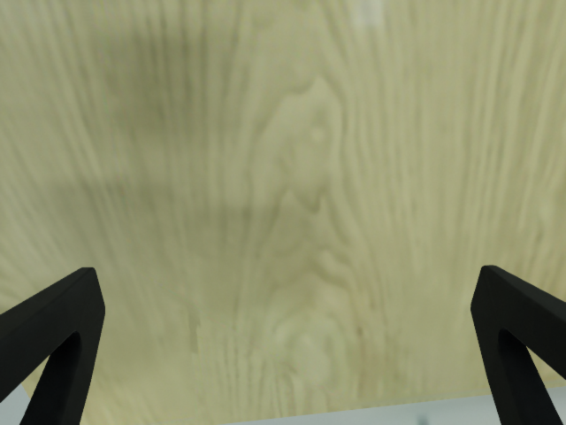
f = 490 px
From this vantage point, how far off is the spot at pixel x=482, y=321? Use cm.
11.4 centimetres

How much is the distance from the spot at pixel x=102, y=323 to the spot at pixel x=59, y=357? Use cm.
1.5 centimetres

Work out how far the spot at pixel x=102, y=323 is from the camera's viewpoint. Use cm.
11.7 centimetres

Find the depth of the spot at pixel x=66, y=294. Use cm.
9.7 centimetres

